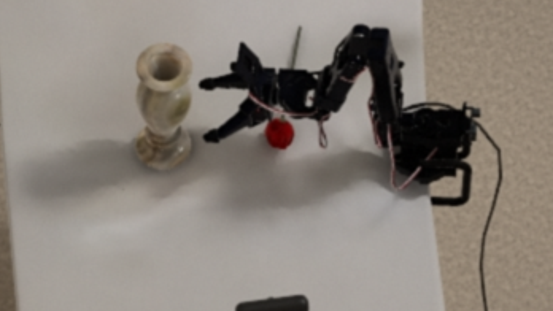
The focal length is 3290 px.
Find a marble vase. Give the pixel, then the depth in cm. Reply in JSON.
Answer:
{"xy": [170, 100], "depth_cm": 427.8}

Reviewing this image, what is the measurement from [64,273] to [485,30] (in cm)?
137.4

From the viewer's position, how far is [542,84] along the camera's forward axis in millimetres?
5430

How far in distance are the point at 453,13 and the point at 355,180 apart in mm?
1145

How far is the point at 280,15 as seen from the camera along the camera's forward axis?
4.54 metres

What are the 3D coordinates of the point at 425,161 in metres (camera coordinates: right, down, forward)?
(0.197, 0.007, 4.366)

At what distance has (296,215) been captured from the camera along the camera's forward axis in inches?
172.21

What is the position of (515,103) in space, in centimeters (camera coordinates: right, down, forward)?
(39.2, -8.5, 540.9)

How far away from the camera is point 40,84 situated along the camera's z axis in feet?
14.68

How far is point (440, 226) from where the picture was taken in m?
5.28

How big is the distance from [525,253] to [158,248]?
3.516 ft

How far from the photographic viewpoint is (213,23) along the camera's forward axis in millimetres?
4535

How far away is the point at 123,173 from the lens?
440.1cm

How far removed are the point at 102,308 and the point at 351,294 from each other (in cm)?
32.7

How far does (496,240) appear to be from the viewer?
5270mm
